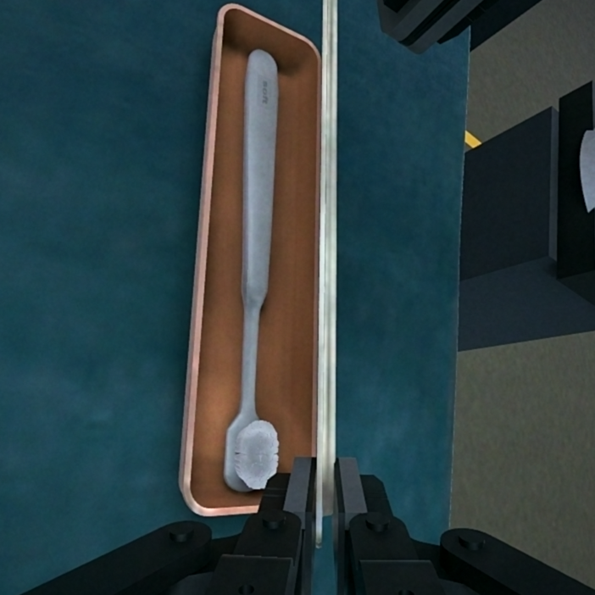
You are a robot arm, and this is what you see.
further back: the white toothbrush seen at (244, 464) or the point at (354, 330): point at (354, 330)
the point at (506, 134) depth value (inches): 17.4
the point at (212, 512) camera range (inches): 6.5
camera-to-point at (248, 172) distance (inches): 8.3
